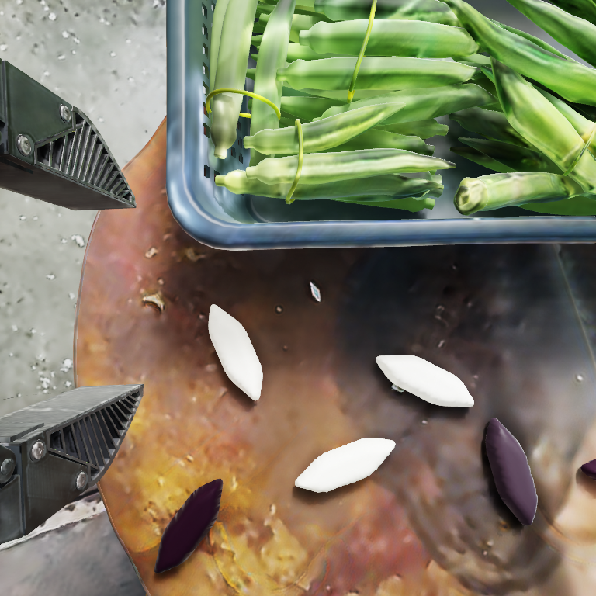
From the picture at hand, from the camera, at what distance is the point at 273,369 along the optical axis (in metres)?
0.338

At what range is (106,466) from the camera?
0.154m

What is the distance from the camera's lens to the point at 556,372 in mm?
336

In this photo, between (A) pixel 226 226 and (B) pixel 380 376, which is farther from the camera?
(B) pixel 380 376

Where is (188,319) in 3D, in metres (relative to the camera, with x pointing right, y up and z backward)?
(-0.082, -0.016, -0.342)

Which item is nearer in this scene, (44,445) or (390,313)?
(44,445)

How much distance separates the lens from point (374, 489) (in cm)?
33.0

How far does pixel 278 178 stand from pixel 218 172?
0.060 metres

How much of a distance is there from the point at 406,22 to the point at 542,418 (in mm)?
285

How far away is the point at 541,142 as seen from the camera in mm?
293

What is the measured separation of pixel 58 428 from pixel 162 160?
0.269 metres

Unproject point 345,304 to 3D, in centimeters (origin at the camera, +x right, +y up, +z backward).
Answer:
(3.6, -0.5, -34.2)

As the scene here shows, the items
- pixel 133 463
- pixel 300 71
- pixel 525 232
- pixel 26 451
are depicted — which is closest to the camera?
pixel 26 451

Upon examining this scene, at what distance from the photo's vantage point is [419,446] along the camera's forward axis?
332mm

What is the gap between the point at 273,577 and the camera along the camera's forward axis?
0.325m

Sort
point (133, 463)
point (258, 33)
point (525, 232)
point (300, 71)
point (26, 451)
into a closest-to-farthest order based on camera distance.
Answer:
point (26, 451) < point (525, 232) < point (300, 71) < point (133, 463) < point (258, 33)

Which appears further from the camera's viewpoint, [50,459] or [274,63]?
[274,63]

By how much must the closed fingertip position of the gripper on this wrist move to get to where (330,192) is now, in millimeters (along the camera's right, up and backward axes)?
(95, 64, -83)

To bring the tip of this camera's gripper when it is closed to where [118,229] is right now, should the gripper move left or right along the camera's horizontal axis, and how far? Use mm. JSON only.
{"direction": "left", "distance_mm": 63}

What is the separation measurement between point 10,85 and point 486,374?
32.6 cm

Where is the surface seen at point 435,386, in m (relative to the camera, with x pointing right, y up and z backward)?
(0.097, -0.062, -0.319)

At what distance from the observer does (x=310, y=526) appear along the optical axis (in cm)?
32.8

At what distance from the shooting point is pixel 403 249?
345 millimetres

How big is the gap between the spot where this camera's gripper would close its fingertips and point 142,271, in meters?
0.159

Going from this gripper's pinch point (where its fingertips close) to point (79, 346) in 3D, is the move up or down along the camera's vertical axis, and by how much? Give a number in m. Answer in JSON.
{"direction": "down", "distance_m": 0.037}

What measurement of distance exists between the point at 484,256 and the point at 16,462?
12.65 inches

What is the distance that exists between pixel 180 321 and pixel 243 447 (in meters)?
0.104
